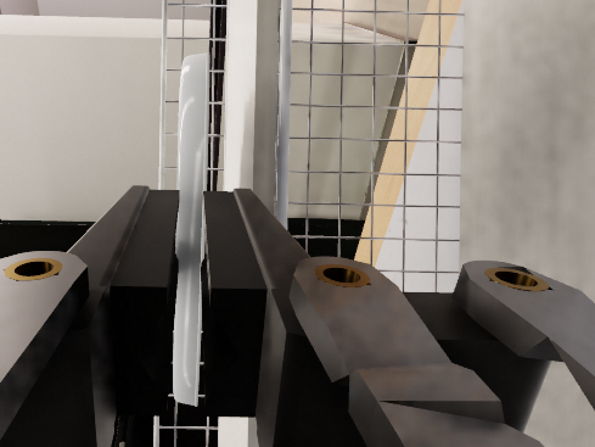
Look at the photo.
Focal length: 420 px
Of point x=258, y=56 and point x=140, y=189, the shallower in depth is point x=140, y=189.
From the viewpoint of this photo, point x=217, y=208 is 9.0 centimetres away.
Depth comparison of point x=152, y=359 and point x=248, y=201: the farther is point x=248, y=201.
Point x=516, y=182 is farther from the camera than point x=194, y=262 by 21.1 centimetres.
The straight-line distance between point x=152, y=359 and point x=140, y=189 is 4.8 centimetres.
